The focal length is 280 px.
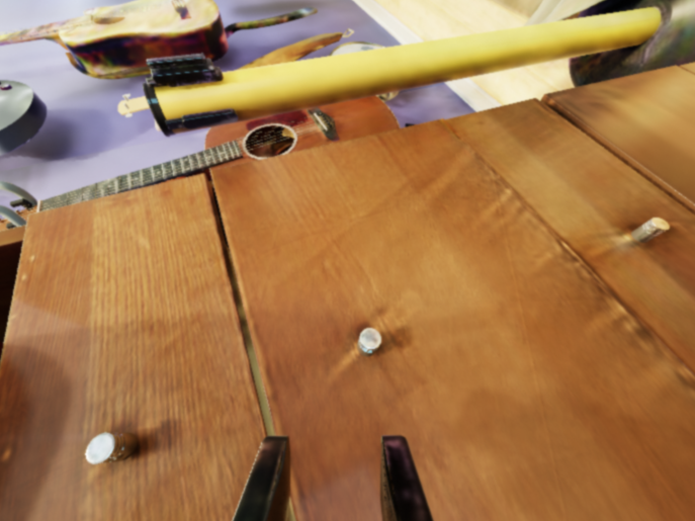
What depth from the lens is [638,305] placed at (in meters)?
0.186

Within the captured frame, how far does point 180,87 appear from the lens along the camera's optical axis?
359 mm

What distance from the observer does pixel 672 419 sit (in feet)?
0.498

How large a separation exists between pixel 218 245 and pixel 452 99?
1.172 m

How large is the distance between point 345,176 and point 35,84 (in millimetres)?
1466

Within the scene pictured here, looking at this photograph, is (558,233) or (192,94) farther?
(192,94)

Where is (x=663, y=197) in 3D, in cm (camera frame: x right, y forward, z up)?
(26.1, 23.9, 5.2)

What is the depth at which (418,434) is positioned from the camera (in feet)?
0.463

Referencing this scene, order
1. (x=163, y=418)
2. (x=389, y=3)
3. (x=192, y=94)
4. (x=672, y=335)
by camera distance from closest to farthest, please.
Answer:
(x=163, y=418) → (x=672, y=335) → (x=192, y=94) → (x=389, y=3)

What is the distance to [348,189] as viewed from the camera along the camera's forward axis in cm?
22.4

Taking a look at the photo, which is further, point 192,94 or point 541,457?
point 192,94

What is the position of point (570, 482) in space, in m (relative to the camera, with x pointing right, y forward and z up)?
(0.104, 0.135, -0.103)

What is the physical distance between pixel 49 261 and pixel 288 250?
153 mm

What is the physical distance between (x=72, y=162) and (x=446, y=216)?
1076 millimetres

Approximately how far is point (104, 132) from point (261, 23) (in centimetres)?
68.8

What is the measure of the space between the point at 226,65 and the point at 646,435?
146.1 cm

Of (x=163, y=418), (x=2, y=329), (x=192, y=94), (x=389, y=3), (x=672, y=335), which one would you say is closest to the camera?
(x=163, y=418)

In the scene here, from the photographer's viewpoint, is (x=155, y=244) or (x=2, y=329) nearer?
(x=155, y=244)

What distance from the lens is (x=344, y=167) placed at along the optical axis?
237mm

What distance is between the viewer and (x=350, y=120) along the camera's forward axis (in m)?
0.661

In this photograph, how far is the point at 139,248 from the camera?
0.186 m

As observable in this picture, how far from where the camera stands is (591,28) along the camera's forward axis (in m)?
0.539

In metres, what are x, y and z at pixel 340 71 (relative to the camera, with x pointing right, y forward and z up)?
(-0.011, 0.414, 0.279)
